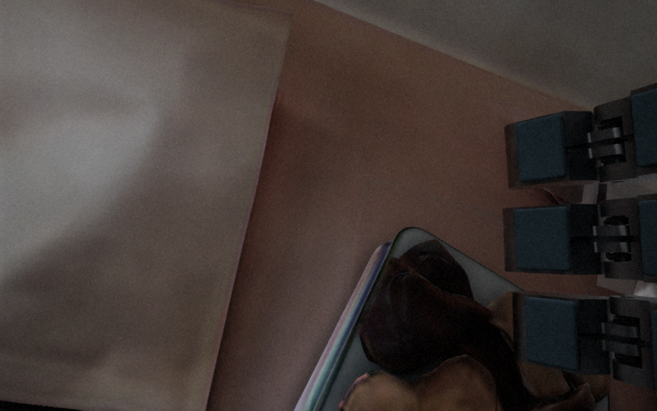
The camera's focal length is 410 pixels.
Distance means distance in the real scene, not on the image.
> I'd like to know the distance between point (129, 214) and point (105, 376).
5.8 cm
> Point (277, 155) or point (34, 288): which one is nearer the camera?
point (34, 288)
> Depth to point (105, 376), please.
14.5 cm
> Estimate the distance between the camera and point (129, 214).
15.9 cm
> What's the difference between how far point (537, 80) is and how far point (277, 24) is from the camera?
18.7 cm
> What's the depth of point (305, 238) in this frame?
23.2 cm
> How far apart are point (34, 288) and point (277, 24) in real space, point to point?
19.2 cm
